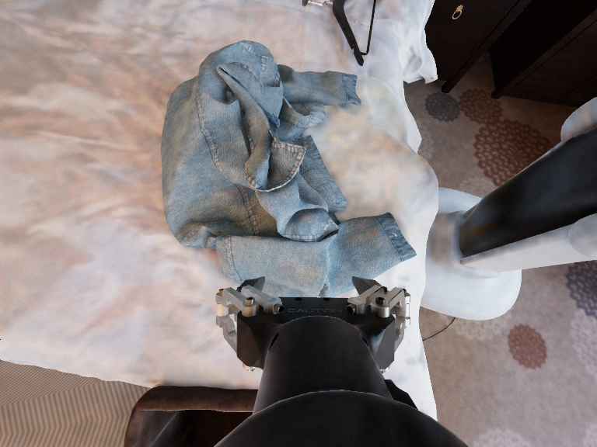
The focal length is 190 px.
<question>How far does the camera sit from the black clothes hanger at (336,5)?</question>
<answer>About 22.8 inches</answer>
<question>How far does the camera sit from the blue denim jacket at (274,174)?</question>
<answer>About 11.0 inches</answer>
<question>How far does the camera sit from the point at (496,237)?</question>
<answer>About 18.9 inches</answer>
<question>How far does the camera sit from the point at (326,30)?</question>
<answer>About 22.8 inches</answer>
